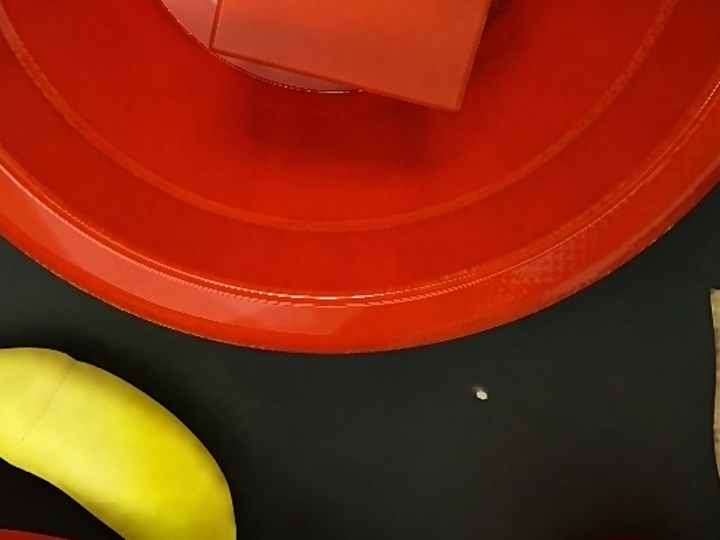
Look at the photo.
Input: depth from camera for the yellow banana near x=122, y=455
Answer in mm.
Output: Roughly 239 mm from the viewpoint.
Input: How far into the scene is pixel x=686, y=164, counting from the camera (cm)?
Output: About 18.7 cm from the camera.
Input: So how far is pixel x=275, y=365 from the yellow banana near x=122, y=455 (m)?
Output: I'd say 0.044 m.
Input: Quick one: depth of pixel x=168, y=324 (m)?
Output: I'd estimate 0.200 m.
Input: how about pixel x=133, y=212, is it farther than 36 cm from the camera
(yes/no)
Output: no
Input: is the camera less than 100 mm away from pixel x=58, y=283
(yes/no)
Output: no
